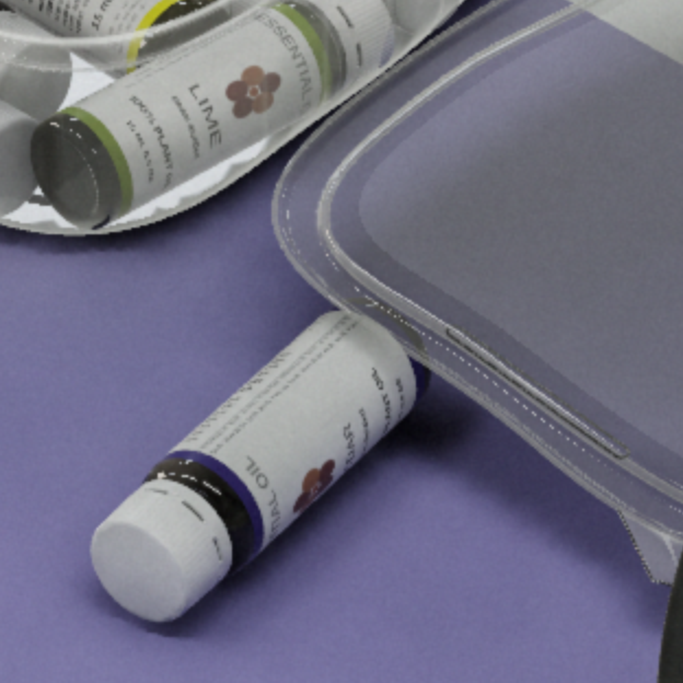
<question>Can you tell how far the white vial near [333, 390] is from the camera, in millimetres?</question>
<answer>963 millimeters</answer>
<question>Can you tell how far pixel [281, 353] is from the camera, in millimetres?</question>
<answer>974 millimeters</answer>
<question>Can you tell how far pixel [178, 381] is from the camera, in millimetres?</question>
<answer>1006 millimeters</answer>
